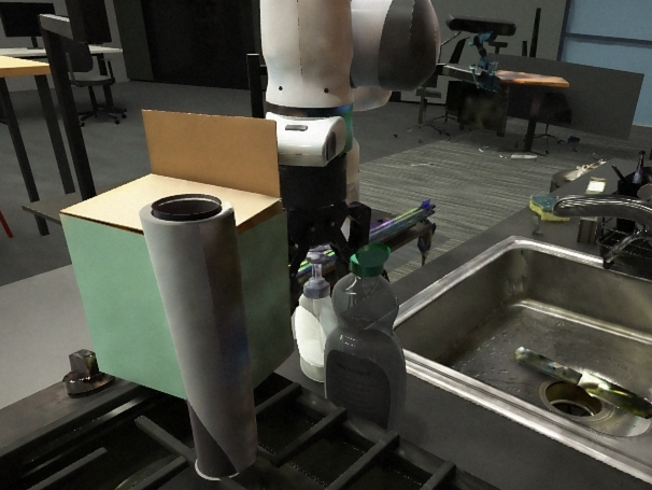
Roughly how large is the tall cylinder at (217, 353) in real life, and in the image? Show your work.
Real size ≈ 20.9 cm
Edge pixels: (182, 193), (243, 470)
Apparent size = √((243 - 182)² + (470 - 193)²) = 284 px
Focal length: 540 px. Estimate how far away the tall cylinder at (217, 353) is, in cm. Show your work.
Depth = focal length × real size / apparent size = 540 × 20.9 / 284 = 39.7 cm
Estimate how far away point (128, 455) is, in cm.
51.9
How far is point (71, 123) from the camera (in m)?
1.193
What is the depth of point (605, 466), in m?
0.578
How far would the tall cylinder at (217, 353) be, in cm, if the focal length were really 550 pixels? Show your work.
Depth = focal length × real size / apparent size = 550 × 20.9 / 284 = 40.5 cm
